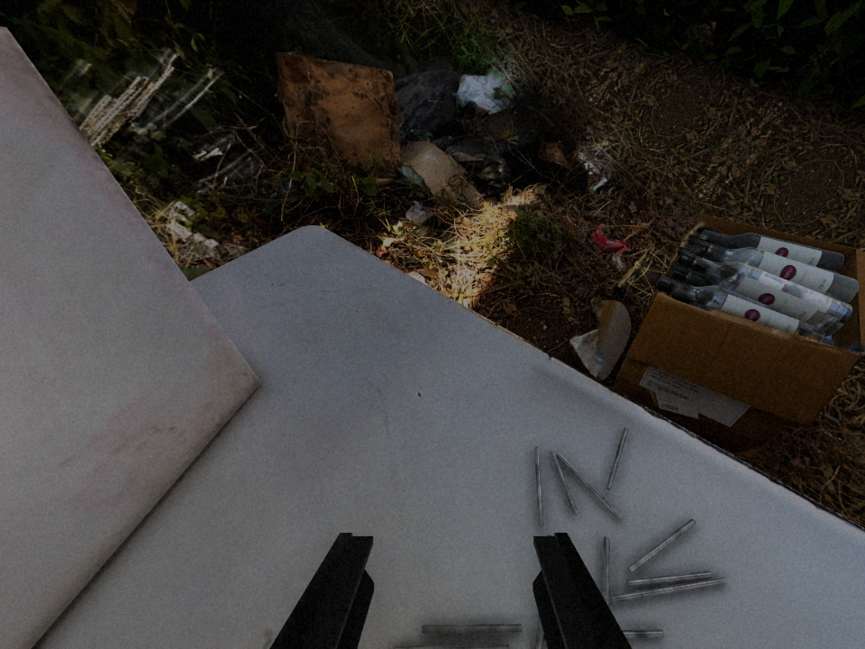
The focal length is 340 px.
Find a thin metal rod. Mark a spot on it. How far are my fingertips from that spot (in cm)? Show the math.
Where the fingertips would meet: at (453, 554), depth ≈ 12.5 cm
Thin metal rod: at (505, 626), depth ≈ 15.2 cm
Ahead = object depth − fingertip depth = 15.2 − 12.5 = 2.7 cm
Right of the fingertips ≈ 2.3 cm
Down from the fingertips ≈ 5.0 cm
Distance = √(ahead² + right² + down²) = √(2.7² + 2.3² + 5.0²) = 6.1 cm
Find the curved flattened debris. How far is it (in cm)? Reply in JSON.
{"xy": [608, 319], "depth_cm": 118.4}
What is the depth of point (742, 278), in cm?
68.7
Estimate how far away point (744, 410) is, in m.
0.756
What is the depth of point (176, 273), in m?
0.168
